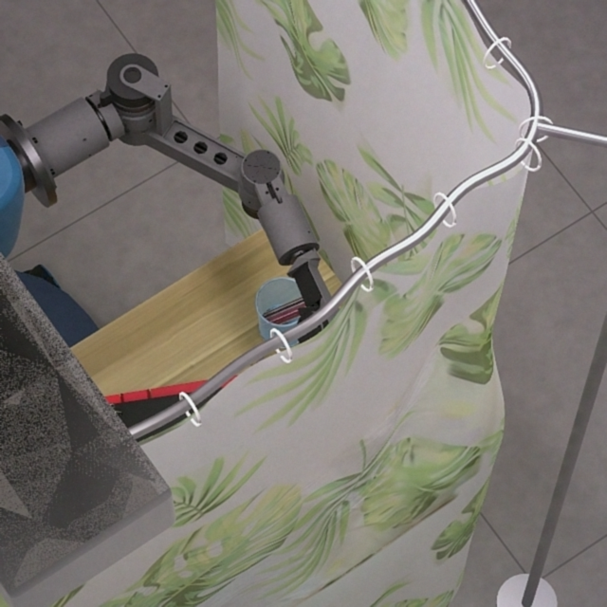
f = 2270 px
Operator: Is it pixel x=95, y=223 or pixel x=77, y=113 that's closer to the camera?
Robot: Pixel x=77, y=113.
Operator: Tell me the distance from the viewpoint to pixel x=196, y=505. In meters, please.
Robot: 2.99 metres.
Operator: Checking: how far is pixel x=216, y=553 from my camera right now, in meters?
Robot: 3.19 metres.
